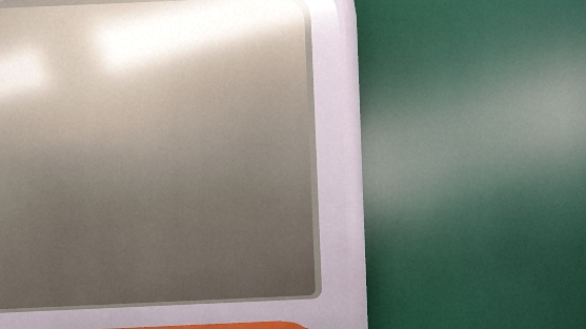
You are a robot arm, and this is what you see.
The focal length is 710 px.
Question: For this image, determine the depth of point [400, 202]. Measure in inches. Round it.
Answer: 5 in.

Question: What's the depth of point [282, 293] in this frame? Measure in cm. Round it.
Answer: 11 cm.

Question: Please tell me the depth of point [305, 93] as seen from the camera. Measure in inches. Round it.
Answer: 4 in.

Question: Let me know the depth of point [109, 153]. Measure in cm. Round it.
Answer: 11 cm.

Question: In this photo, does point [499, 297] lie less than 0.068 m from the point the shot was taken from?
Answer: Nope.

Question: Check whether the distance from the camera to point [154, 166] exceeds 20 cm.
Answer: Nope.

